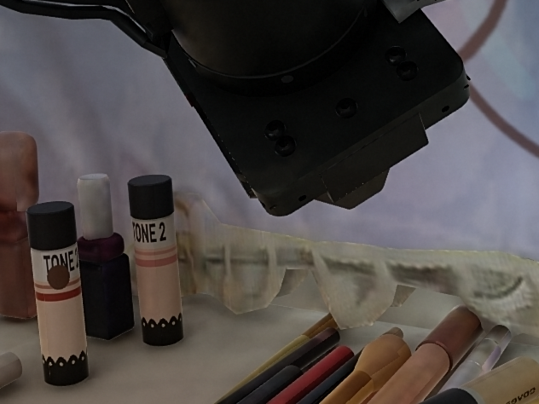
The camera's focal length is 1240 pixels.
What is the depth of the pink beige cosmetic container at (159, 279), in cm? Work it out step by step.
Real size ≈ 5.9 cm
Edges: (152, 219), (164, 345)
Size in the image = √((164 - 152)² + (345 - 219)²) = 127 px
Distance = focal length · real size / size in the image = 1240 · 5.9 / 127 = 57.6 cm
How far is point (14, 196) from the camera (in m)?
0.593
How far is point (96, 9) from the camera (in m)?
0.320
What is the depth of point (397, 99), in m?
0.326
